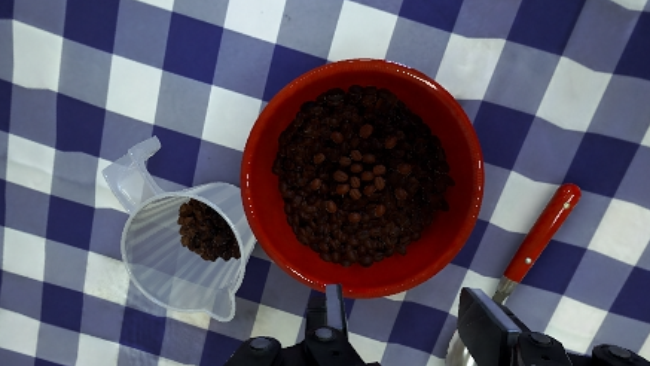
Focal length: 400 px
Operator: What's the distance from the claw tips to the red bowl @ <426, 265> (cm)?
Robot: roughly 12.5 centimetres
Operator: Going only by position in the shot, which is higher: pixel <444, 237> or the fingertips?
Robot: pixel <444, 237>
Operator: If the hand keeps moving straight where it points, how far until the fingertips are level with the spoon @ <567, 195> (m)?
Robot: roughly 0.145 metres
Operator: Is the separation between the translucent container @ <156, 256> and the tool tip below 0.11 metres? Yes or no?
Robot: no
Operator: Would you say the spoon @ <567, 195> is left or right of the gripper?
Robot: right
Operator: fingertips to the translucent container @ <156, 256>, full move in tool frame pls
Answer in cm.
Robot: left: 15.4 centimetres, down: 2.5 centimetres, forward: 12.4 centimetres
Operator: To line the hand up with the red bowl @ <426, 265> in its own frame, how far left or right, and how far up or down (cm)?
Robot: right: 4.3 centimetres, down: 2.7 centimetres
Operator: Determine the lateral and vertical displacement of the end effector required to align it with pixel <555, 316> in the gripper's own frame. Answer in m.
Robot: right: 0.168 metres, down: 0.089 metres
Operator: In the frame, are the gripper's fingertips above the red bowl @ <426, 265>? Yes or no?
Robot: no
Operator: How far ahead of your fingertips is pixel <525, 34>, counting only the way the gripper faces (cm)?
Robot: roughly 15.6 centimetres
